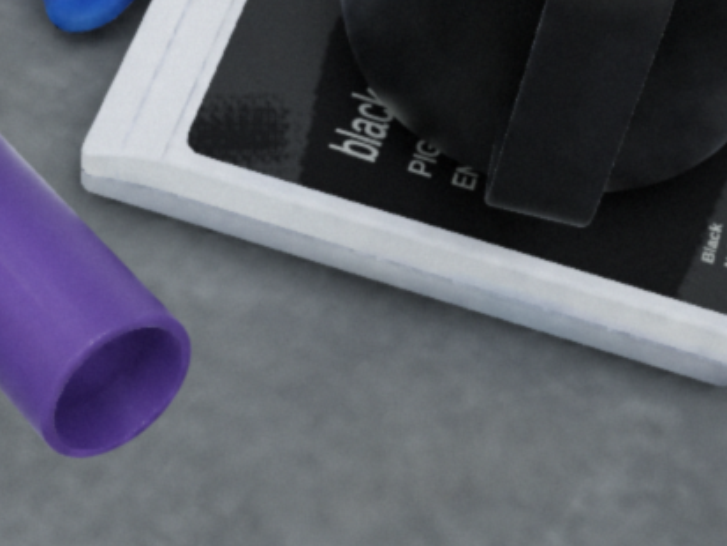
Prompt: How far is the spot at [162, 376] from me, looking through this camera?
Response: 6.4 inches

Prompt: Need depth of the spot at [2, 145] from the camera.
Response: 6.6 inches

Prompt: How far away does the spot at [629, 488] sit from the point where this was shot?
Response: 13.4 inches

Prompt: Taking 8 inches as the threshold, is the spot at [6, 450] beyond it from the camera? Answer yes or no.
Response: Yes

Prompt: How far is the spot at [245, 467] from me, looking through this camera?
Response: 12.8 inches

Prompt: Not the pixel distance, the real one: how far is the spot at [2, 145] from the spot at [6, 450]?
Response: 6.5 inches

